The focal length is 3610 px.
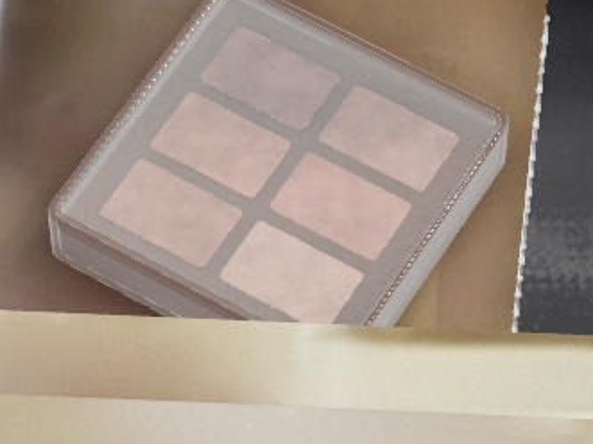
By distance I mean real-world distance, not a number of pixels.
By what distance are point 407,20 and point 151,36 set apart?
4.5 centimetres

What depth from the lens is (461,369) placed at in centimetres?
50.0

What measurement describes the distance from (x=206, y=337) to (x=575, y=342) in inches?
2.02

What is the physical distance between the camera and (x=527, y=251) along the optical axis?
1.920 feet

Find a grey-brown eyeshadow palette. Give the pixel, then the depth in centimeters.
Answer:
(344,142), 60.1 centimeters

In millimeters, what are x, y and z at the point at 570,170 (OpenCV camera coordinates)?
(45, -8, 593)

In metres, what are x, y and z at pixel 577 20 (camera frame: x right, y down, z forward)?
(0.047, -0.034, 0.609)

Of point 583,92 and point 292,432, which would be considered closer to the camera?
point 292,432

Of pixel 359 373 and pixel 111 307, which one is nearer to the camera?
pixel 359 373

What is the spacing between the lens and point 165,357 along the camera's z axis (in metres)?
0.50

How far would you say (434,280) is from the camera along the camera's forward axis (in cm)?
60.2

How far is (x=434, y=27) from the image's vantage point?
629 millimetres

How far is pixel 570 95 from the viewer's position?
601 millimetres

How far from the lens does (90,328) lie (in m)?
0.50

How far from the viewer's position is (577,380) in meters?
0.50

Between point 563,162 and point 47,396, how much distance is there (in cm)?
12.9

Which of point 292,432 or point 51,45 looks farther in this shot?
point 51,45

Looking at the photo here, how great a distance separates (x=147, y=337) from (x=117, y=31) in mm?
136
